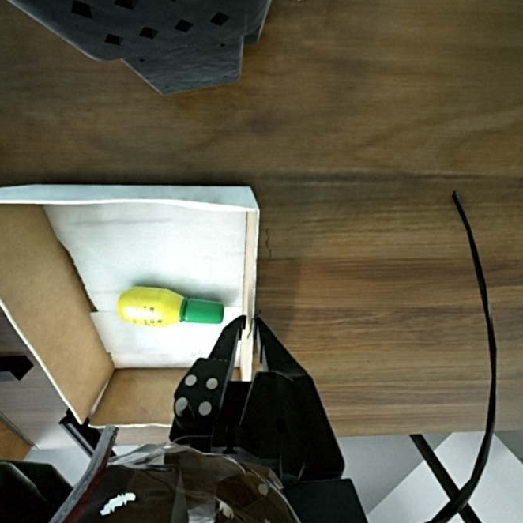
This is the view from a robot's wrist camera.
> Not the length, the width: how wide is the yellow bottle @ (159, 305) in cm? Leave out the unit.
3.5
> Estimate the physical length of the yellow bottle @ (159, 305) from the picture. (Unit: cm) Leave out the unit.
6.1
